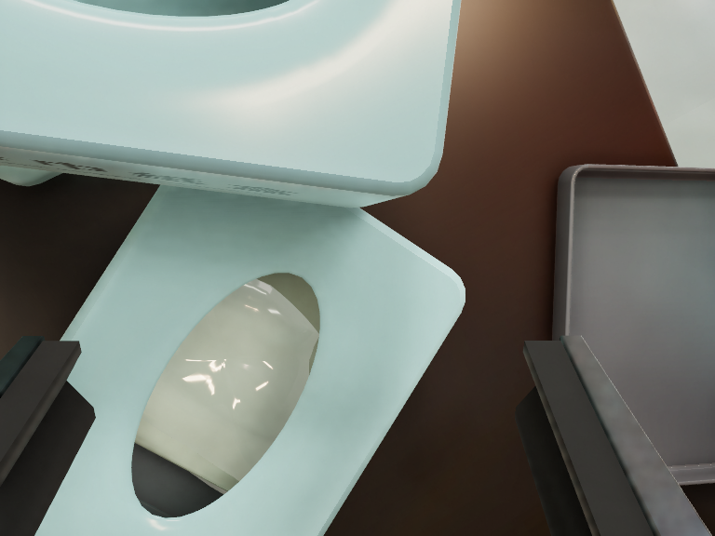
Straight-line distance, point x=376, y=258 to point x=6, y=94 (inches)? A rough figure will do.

Somewhere around 5 inches.

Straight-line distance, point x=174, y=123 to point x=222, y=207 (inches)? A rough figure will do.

Somewhere around 3 inches.

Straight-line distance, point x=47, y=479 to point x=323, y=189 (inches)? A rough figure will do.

Somewhere around 3 inches.

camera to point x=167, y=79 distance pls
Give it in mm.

It's roughly 149 millimetres from the lens.

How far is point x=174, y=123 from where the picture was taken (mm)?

It's 149 millimetres away.

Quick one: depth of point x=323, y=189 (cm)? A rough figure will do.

Roughly 17 centimetres from the viewpoint.

